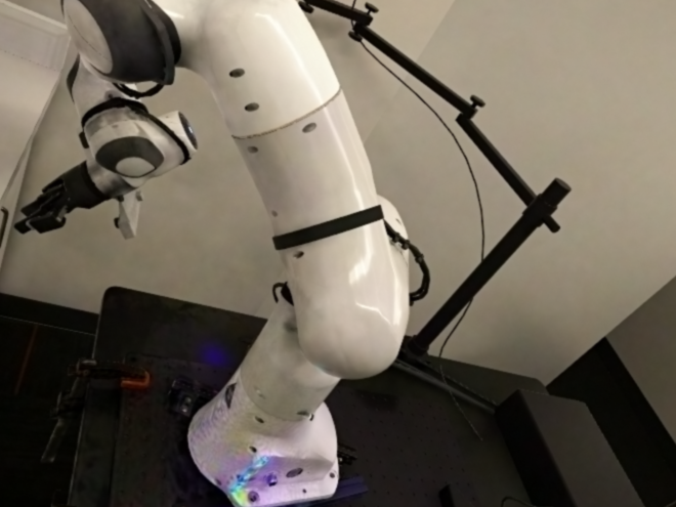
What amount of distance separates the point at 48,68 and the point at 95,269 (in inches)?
24.27

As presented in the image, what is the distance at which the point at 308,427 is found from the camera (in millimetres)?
716

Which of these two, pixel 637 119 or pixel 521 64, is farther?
pixel 637 119

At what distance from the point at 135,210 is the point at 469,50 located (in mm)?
941

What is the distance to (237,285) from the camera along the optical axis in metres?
1.754

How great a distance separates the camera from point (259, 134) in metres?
0.481

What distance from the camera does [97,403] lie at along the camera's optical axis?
2.568ft

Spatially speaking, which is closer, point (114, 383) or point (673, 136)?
point (114, 383)

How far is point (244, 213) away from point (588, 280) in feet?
4.430

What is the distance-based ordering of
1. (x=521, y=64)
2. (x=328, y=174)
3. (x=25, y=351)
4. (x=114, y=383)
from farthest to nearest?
(x=25, y=351)
(x=521, y=64)
(x=114, y=383)
(x=328, y=174)

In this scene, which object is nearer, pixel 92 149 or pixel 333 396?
pixel 92 149

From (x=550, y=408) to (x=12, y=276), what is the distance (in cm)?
143.5

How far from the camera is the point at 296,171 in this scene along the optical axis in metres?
0.493

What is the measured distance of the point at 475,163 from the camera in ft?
5.602

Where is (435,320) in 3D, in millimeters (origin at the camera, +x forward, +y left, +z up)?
(1149, -196, -133)

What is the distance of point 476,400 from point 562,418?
16.8 cm

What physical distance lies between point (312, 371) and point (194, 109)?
91.1cm

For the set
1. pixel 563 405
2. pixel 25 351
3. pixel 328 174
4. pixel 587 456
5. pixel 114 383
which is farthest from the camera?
pixel 25 351

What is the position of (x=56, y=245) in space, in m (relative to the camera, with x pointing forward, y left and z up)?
(1.545, 0.771, 0.023)

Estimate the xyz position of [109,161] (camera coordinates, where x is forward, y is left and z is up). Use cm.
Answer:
(83.2, 33.9, 13.6)

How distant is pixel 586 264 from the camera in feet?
6.883

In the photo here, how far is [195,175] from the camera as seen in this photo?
4.813 ft

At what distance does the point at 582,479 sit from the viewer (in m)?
1.046
